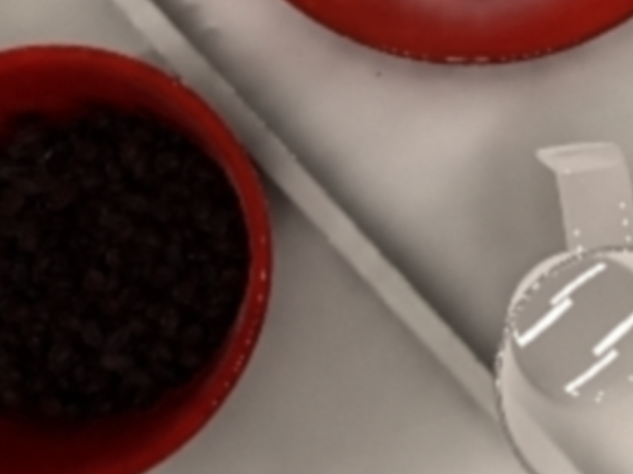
> camera to the coffee beans at [214, 247] distance pls
250mm
> Quick one: depth of pixel [424, 56]?
232mm
> Is pixel [528, 56] or is pixel [257, 426] the farther one from the camera?
Pixel [257, 426]
> What is the direct line distance between the coffee beans at [214, 247] and pixel [473, 466]?
144mm
> Where along the depth axis is pixel [16, 363], counting from the camera?
279mm
> Depth of pixel [473, 466] from the viewer?
250mm
